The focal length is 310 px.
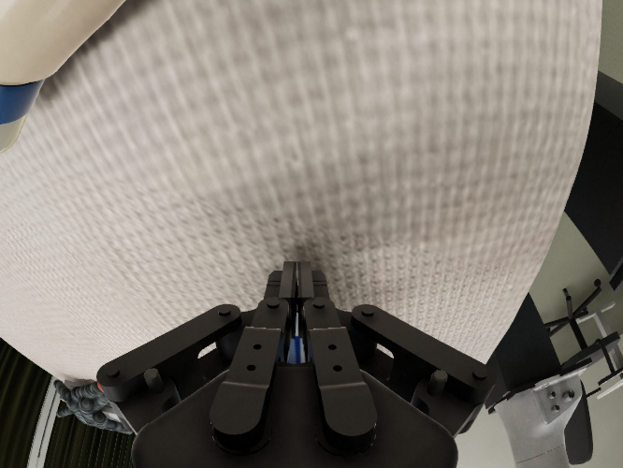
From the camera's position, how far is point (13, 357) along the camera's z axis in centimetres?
54.5

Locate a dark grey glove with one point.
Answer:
[91, 397]

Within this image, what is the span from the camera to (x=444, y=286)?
0.194 meters

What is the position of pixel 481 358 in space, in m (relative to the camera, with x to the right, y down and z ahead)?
(0.194, 0.143, 0.301)

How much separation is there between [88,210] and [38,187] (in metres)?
0.037

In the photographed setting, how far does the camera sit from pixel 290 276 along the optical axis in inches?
5.56

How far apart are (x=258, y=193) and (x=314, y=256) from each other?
50 mm

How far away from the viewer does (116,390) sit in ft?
0.234

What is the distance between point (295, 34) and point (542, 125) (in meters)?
0.119

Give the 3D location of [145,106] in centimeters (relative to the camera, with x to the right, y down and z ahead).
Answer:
(-6.7, -5.1, 10.6)

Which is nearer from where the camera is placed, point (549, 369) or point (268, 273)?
point (268, 273)

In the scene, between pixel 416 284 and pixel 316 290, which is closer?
pixel 316 290

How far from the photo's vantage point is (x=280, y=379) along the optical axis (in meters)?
0.083

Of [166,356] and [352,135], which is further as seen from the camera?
[352,135]

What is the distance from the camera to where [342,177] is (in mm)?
134

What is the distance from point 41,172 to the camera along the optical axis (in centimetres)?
12.2

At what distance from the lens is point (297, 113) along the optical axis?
0.114 metres

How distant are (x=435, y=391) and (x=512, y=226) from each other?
0.408 ft
